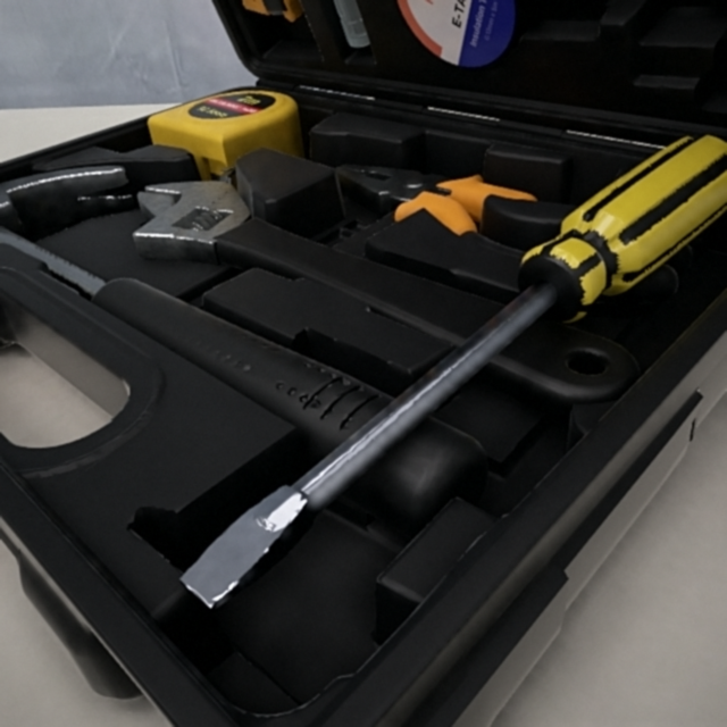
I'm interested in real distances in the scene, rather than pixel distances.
How distant is point (573, 255) from point (574, 51)?
Answer:
They're about 0.102 m apart.
How distant is the large screwdriver at (570, 265) from point (352, 409)?
Answer:
They're about 0.057 m apart.
How distant is point (713, 450) from point (519, 393)?
Answer:
They're about 0.045 m apart.
How distant is point (466, 74) from point (101, 232)?
Answer:
They're about 0.145 m apart.
